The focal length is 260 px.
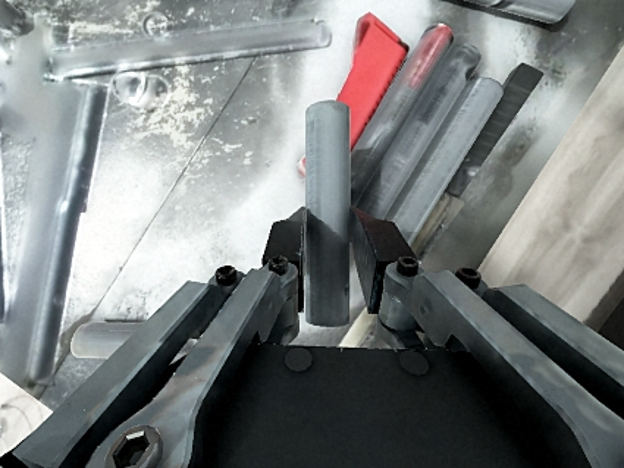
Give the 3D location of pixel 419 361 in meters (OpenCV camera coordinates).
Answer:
(0.018, 0.022, 0.044)

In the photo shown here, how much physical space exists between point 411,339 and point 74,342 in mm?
219

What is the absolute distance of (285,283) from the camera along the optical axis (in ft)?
0.209

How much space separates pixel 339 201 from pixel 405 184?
8.6 centimetres

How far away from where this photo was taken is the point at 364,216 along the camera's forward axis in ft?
0.351

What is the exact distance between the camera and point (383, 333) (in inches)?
2.94

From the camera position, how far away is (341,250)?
0.119 m

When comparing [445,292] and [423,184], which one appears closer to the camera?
[445,292]

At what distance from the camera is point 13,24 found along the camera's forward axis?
0.194 m

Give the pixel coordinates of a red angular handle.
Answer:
[364,93]

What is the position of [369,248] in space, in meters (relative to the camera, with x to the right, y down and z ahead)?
(0.018, 0.005, 0.084)

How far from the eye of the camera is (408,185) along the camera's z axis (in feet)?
0.601

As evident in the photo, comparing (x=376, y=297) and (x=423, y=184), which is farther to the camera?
(x=423, y=184)

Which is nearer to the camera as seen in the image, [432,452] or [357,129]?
[432,452]

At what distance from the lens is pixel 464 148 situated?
18.0cm

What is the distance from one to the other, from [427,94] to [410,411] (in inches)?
7.81

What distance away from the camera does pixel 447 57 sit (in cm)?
18.7

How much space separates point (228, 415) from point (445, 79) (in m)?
0.217
